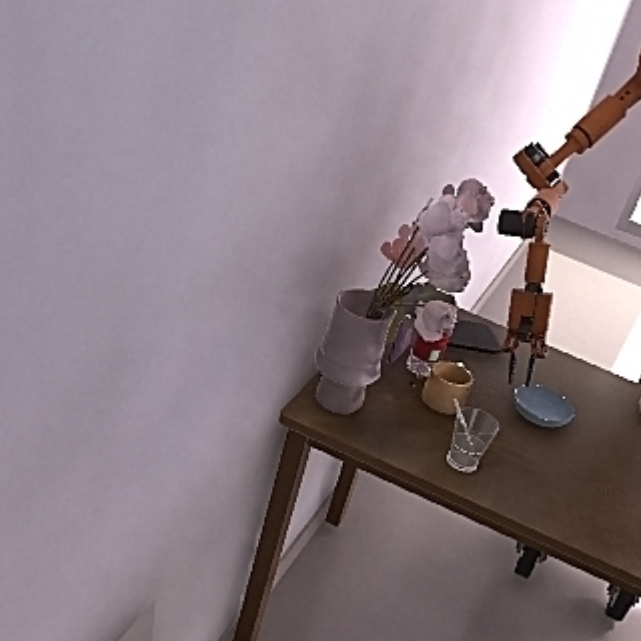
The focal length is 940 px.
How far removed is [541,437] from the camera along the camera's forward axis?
1.95 m

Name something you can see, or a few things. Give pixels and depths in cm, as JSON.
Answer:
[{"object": "flower vase", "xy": [339, 387], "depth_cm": 182.1}]

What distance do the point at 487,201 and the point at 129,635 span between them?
36.05 inches

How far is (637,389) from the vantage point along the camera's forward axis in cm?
224.4

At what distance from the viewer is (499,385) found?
82.65 inches

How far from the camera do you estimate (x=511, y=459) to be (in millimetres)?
1849

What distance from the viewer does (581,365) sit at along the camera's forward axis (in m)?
2.28

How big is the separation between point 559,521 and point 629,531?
0.15m

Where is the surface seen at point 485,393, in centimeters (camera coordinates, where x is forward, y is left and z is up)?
(205.3, -36.7, -16.4)

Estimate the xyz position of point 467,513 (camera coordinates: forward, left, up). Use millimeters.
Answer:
(1801, -290, -381)

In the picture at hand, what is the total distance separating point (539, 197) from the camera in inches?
81.06

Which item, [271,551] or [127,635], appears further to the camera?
[271,551]

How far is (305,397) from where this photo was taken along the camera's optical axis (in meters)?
1.87

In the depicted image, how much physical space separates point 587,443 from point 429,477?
0.44 metres

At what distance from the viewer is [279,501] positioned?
1.96m

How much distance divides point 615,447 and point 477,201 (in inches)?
28.46
